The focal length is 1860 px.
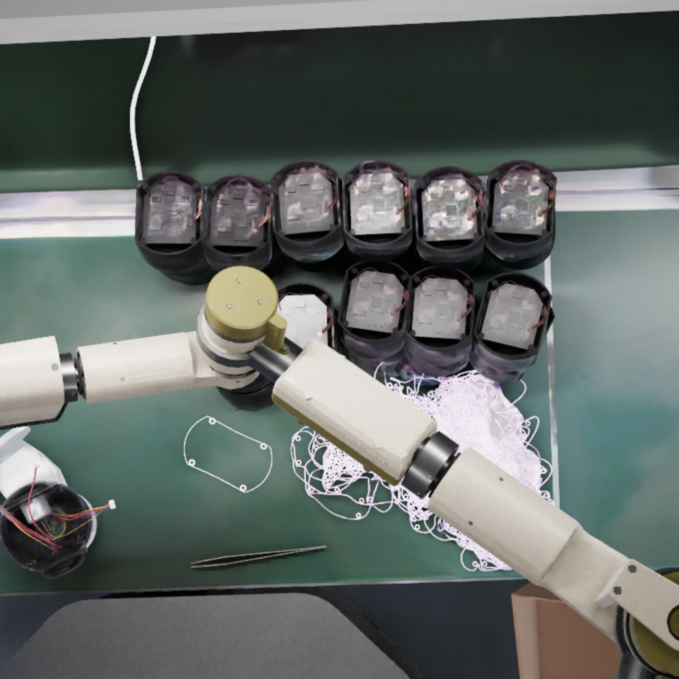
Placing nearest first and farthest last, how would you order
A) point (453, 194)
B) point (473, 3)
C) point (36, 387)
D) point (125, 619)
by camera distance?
point (473, 3), point (36, 387), point (453, 194), point (125, 619)

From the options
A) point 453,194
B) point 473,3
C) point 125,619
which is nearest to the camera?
point 473,3

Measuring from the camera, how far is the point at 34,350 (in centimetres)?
128.1

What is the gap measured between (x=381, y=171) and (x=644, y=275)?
11.63 inches

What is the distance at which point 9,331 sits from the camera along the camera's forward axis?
1888 millimetres

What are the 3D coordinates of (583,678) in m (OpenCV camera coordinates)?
(0.349, 0.484, 2.656)

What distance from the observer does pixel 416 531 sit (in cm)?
184.1

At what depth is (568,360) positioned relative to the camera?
72.72 inches

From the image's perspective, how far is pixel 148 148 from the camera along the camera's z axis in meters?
1.898

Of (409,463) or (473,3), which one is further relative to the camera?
(409,463)

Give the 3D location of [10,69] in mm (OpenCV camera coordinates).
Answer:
(-339, -278, 1915)

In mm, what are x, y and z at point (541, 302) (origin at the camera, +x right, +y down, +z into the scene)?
(191, -35, 1758)

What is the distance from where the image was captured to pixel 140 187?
1.762 metres

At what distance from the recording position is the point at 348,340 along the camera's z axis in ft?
5.813

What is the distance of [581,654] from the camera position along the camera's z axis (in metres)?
2.659

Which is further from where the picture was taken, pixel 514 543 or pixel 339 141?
pixel 339 141

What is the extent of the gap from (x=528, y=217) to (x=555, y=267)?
13.7 centimetres

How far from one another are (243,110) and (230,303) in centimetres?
62.6

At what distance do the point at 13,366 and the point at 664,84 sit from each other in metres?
0.854

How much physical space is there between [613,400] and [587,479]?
82 millimetres

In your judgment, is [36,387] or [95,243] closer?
[36,387]

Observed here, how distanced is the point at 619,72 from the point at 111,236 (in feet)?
1.765

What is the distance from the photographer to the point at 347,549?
184.4 centimetres
